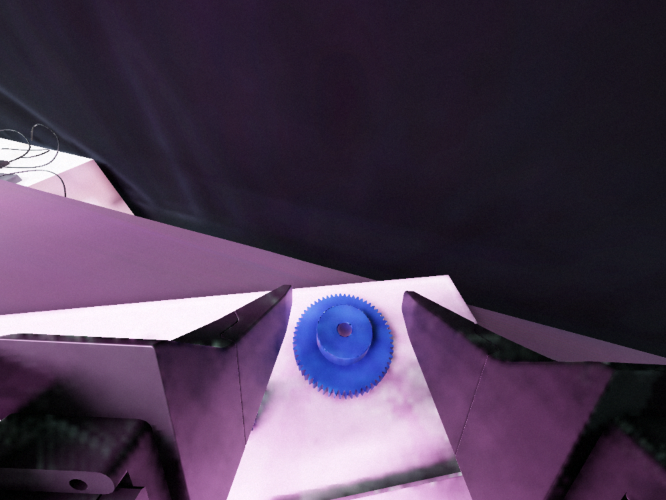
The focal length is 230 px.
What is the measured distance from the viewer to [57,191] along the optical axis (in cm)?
67.0

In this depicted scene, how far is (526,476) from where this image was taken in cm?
4.6

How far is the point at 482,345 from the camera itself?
0.198ft

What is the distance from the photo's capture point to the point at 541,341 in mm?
161

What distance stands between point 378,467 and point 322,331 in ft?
0.219

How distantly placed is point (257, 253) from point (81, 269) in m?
0.140

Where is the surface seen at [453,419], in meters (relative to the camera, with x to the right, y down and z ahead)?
(0.037, 0.051, 0.068)

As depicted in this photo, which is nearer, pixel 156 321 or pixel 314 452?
pixel 314 452

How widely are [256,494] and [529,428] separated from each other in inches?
4.60

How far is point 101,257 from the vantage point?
19.5 cm

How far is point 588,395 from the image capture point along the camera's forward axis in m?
0.036

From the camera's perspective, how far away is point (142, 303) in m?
0.161

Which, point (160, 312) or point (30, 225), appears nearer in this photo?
point (160, 312)

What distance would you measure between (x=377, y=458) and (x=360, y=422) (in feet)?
0.051

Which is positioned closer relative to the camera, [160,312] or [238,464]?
[238,464]

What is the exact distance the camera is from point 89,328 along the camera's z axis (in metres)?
0.147

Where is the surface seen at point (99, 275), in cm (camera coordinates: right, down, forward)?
(-18.8, 2.1, 18.3)
